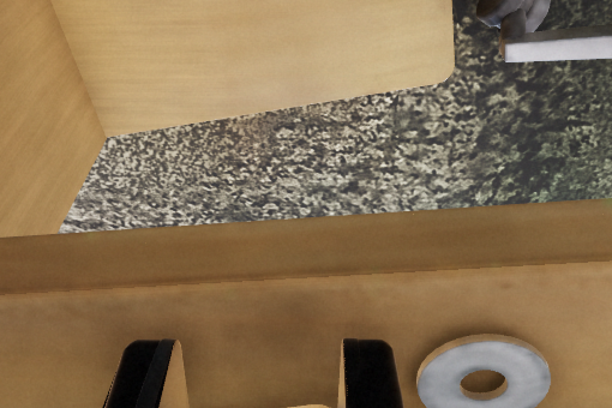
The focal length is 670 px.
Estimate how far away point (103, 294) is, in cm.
9.6
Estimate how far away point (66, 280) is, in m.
0.099
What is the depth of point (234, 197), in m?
0.918
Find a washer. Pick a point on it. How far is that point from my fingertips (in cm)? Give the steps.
Where the fingertips would meet: at (262, 390), depth ≈ 8.9 cm
Washer: at (475, 351), depth ≈ 9.5 cm
Forward = object depth − fingertip depth = 9.5 − 8.9 = 0.6 cm
Right of the fingertips ≈ 3.0 cm
Down from the fingertips ≈ -0.3 cm
Distance = √(forward² + right² + down²) = √(0.6² + 3.0² + (-0.3)²) = 3.1 cm
